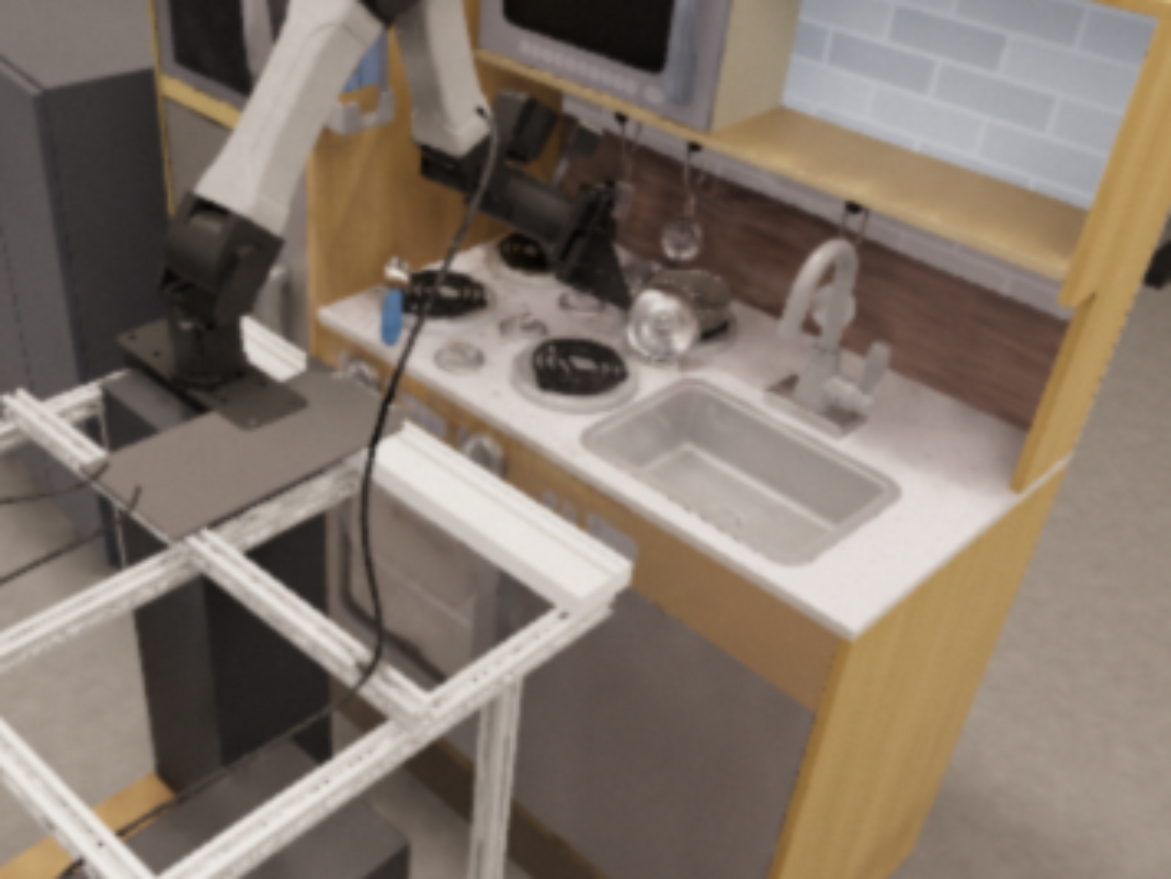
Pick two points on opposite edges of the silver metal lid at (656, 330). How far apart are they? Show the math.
True span: about 8.6 cm
Endpoints: (642, 361), (679, 286)
Span in the image = sqrt((679 - 642)^2 + (361 - 286)^2) = 84 px
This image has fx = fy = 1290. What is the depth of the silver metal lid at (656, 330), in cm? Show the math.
Distance from the camera = focal length * true span / span in the image = 1290 * 8.6 / 84 = 132.1 cm
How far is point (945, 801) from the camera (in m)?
1.70
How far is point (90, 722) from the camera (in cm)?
175.4
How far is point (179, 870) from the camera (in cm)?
73.8
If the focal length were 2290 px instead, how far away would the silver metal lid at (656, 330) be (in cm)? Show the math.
Distance from the camera = focal length * true span / span in the image = 2290 * 8.6 / 84 = 234.5 cm
